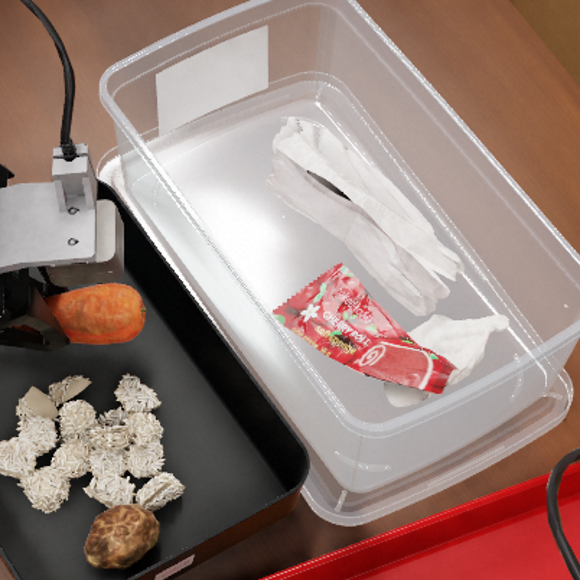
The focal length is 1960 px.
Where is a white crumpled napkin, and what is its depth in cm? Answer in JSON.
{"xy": [355, 191], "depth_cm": 125.6}
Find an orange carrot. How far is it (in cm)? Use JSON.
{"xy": [77, 309], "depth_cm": 118.4}
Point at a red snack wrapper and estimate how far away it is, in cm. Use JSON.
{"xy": [336, 302], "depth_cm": 124.9}
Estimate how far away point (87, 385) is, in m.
1.208
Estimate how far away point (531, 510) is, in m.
1.195
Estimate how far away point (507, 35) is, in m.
1.420
